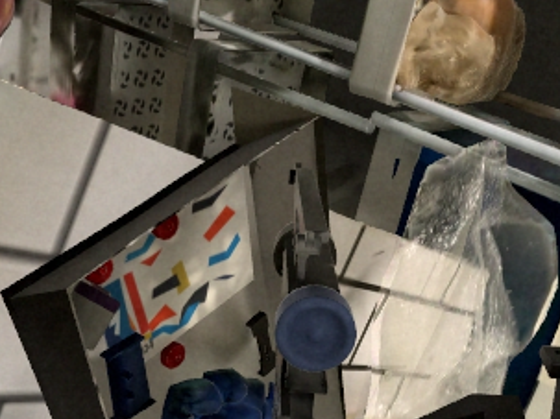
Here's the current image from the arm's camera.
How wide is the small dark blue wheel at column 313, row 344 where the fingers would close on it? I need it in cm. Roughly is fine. About 2 centimeters
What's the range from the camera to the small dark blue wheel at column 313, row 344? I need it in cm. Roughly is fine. About 21 centimeters
